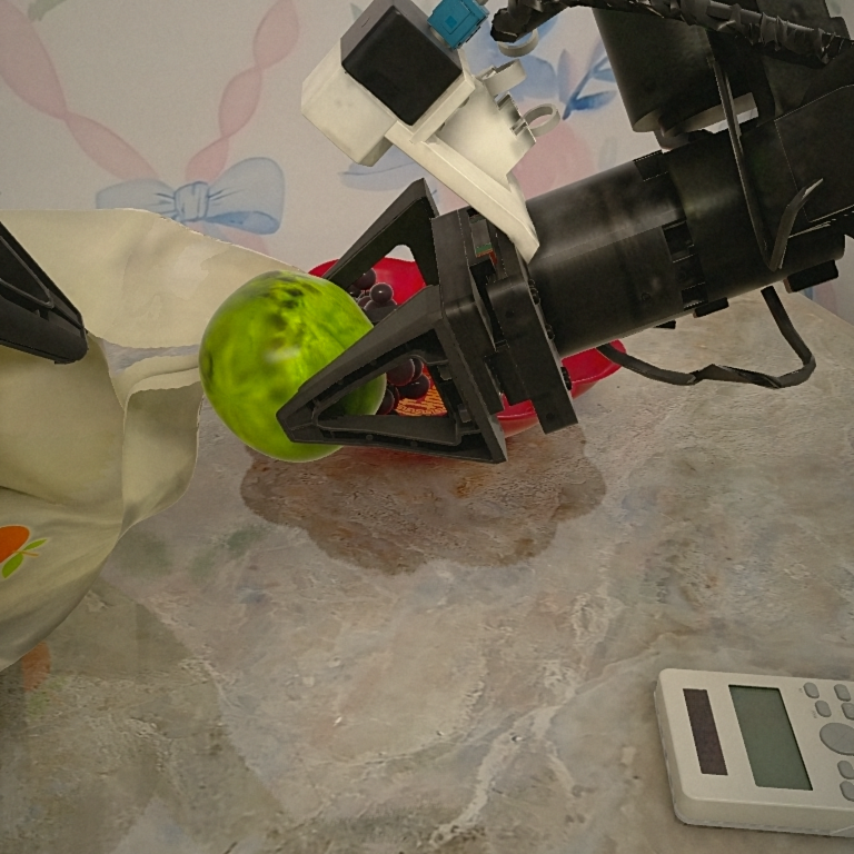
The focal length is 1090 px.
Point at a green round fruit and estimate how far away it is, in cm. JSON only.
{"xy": [265, 319], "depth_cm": 39.1}
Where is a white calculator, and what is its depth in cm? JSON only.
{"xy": [776, 735], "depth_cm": 45.7}
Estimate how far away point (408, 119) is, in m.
0.35
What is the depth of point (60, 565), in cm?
47.4
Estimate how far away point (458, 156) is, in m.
0.37
